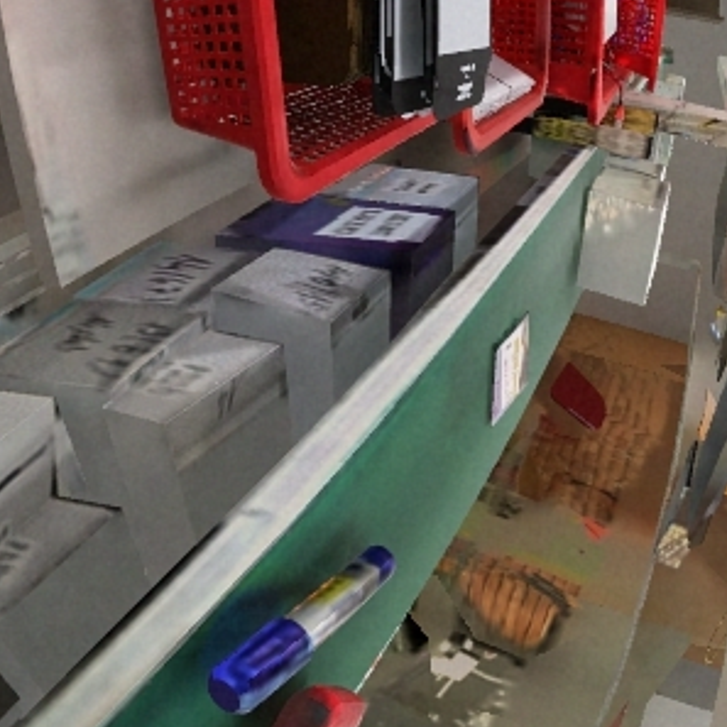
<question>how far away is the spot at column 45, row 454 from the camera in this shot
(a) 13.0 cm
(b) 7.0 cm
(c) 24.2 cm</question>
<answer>(c)</answer>
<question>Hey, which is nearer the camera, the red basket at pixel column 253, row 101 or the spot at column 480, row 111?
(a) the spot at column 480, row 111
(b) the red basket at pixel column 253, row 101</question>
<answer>(b)</answer>
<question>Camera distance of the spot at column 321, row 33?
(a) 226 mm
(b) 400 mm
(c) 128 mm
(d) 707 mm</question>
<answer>(a)</answer>
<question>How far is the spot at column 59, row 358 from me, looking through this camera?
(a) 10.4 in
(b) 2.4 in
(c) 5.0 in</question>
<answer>(a)</answer>
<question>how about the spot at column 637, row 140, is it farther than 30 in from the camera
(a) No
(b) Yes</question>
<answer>(a)</answer>
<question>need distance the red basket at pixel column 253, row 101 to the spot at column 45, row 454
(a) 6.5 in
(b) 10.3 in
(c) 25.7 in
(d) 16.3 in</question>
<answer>(a)</answer>
